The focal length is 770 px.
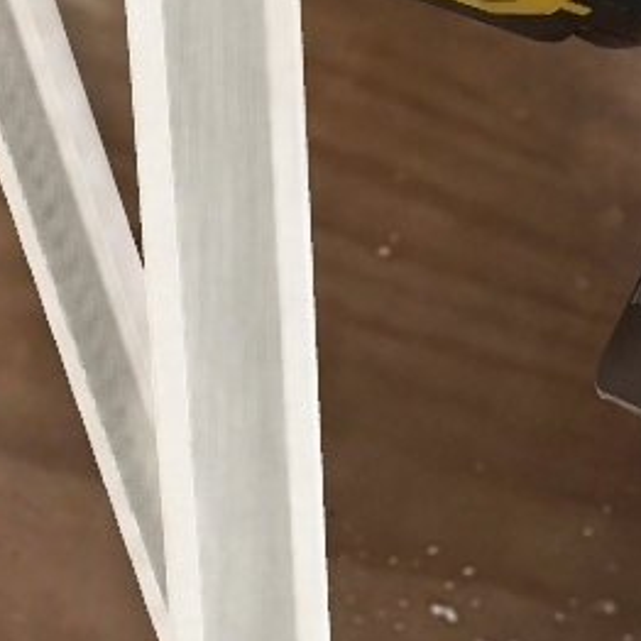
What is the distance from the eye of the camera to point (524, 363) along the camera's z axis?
217mm

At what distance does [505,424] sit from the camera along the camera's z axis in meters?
0.218

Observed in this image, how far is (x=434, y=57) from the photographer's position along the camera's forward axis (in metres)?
0.207

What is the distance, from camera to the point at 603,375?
0.116 metres

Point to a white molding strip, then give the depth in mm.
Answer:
[250, 407], 97 mm

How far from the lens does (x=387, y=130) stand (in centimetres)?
20.7

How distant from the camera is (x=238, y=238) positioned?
3.73 inches

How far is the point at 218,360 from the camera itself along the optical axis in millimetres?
96

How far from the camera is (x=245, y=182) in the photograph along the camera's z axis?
0.094 metres
